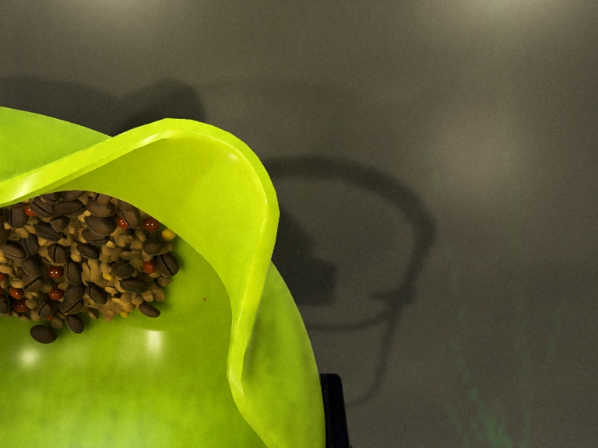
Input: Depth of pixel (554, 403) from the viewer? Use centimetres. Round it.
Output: About 24 cm
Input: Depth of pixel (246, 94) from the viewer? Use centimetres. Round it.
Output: About 16 cm
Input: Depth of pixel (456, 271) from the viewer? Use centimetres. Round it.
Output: About 19 cm
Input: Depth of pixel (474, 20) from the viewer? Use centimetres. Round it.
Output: About 13 cm
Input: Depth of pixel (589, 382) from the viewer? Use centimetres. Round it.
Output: About 23 cm
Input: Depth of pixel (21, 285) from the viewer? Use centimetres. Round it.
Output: About 16 cm
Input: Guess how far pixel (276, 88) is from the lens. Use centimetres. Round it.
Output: About 15 cm
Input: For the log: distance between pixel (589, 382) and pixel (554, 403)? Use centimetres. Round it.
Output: About 3 cm
